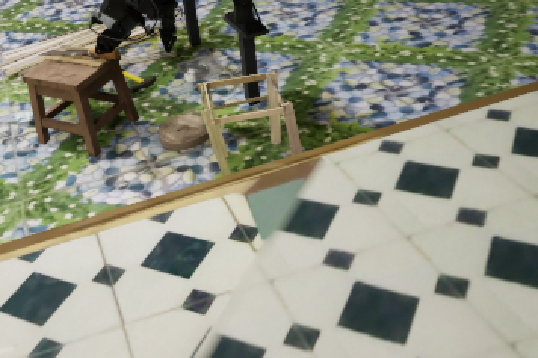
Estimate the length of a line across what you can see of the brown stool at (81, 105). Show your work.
Real size ~ 34.8 cm
Edge pixels: (33, 117), (130, 93)
Apparent size = sqrt((130 - 33)**2 + (117 - 93)**2) = 100 px
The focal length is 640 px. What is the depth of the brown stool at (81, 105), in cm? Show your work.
Distance = focal length * real size / apparent size = 640 * 34.8 / 100 = 222.7 cm
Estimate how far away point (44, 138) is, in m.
2.27
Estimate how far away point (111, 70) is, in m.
2.18
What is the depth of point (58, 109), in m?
2.30
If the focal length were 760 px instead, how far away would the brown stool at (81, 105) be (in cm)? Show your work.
Distance = focal length * real size / apparent size = 760 * 34.8 / 100 = 264.5 cm
